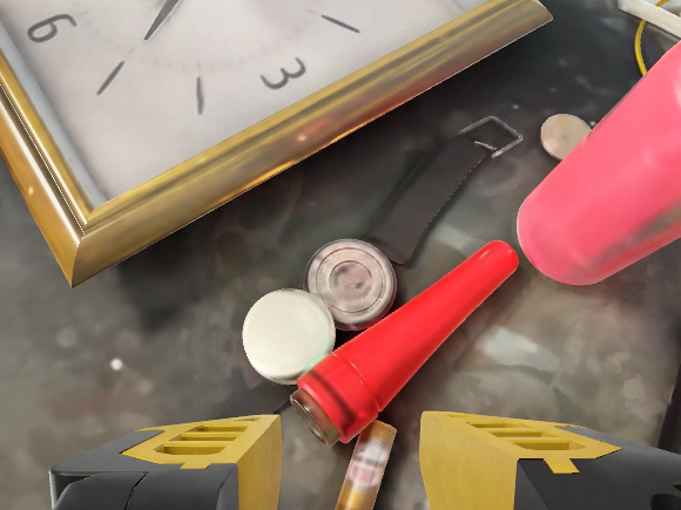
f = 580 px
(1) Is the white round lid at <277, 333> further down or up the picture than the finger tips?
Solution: Up.
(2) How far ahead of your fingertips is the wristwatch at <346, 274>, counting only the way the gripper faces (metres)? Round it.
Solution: 0.13 m.
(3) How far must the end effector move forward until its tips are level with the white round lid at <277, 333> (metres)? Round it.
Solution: 0.10 m.
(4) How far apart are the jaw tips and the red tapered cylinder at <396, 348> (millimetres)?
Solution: 97 mm.
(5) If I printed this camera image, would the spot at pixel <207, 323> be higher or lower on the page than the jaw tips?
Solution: Higher.
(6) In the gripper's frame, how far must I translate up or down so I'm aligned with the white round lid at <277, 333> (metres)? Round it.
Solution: 0.01 m down.
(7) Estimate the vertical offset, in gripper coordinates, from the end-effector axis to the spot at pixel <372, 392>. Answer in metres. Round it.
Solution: 0.03 m down.
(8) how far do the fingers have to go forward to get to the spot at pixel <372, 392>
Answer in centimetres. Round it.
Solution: 8 cm.
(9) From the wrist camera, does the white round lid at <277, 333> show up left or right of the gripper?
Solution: Left.
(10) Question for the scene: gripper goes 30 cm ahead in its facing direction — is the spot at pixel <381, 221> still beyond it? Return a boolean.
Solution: False
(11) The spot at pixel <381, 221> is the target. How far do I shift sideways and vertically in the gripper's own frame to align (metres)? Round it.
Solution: 0.02 m right and 0.03 m up.
